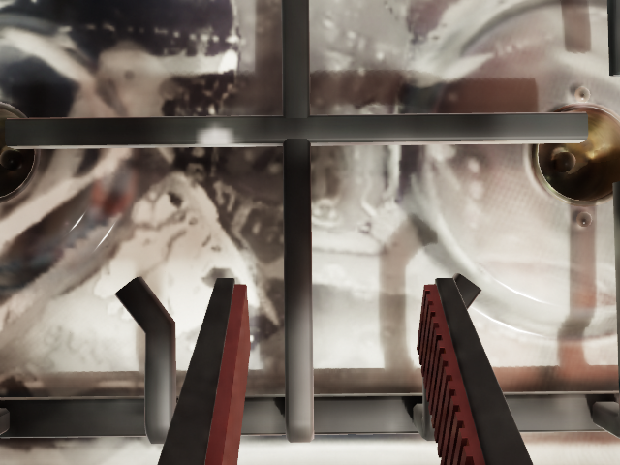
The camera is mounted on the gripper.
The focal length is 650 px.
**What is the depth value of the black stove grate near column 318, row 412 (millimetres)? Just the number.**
261

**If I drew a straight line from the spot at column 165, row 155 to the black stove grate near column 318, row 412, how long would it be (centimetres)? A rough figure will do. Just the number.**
13

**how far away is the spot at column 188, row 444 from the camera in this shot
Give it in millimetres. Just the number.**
118

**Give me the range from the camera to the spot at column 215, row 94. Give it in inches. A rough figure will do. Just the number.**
11

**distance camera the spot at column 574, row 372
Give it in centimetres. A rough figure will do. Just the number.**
28

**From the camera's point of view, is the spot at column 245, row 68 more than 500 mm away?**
No.

